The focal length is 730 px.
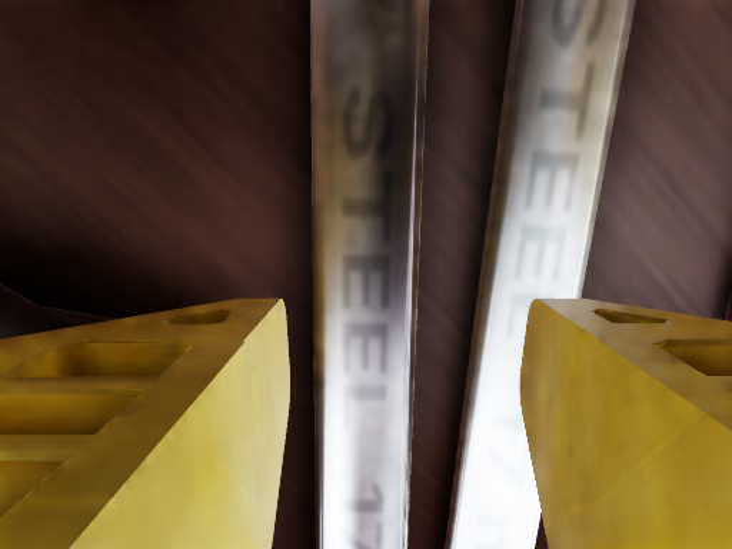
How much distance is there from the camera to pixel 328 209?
90 mm

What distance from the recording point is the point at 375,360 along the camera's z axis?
0.10m

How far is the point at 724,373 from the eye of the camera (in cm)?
6.2

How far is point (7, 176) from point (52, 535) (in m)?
0.08

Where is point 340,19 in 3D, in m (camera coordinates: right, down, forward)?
(-0.003, -0.029, 0.083)

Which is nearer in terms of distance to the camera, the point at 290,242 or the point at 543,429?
the point at 543,429

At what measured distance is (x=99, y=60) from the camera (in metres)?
0.09

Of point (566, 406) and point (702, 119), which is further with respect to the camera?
point (702, 119)

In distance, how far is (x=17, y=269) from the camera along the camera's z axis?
104mm

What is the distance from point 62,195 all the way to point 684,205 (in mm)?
86

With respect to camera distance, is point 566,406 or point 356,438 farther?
point 356,438

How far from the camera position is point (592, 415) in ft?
0.20

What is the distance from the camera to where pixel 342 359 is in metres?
0.10

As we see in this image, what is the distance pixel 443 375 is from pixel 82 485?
0.08 metres

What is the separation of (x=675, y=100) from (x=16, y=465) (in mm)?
90

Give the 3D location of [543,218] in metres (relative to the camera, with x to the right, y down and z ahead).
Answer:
(0.023, -0.007, 0.095)

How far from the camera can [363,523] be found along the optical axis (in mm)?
105
